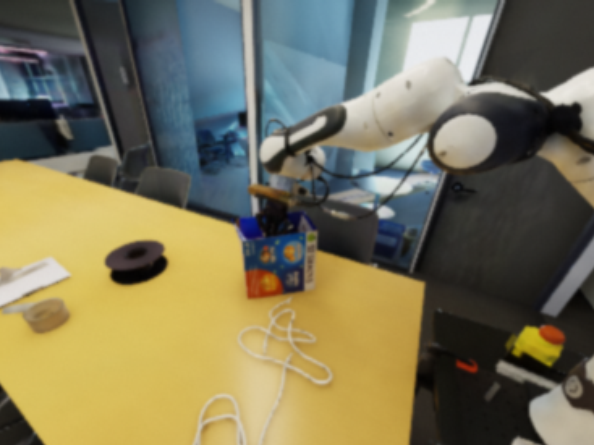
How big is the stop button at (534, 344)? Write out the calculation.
Physical span ≈ 11.0 cm
Endpoints: (524, 369), (543, 325)
Apparent span = √((543 - 524)² + (369 - 325)²) = 48 px
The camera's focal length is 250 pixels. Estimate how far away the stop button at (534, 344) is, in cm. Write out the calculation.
Depth = focal length × physical span / apparent span = 250 × 11.0 / 48 = 57.3 cm
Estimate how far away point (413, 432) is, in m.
1.330
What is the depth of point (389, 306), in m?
0.801
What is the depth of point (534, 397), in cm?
48.0
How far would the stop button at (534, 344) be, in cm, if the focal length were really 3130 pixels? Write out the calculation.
Depth = focal length × physical span / apparent span = 3130 × 11.0 / 48 = 717.3 cm
